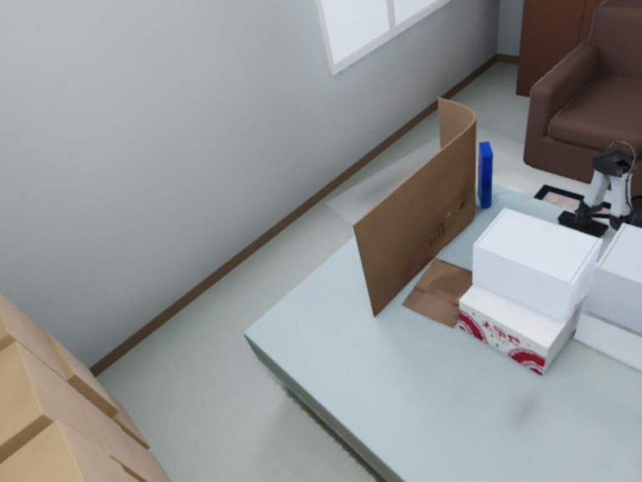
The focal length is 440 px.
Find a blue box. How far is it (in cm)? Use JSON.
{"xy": [486, 166], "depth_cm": 207.9}
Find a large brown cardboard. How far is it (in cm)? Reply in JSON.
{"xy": [396, 261], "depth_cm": 186.6}
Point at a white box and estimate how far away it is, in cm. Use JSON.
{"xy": [521, 270], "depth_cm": 149.1}
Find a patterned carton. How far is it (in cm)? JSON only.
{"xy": [511, 339], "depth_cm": 158.4}
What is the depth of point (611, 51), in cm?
292.6
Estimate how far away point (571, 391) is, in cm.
152.9
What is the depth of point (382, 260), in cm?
178.3
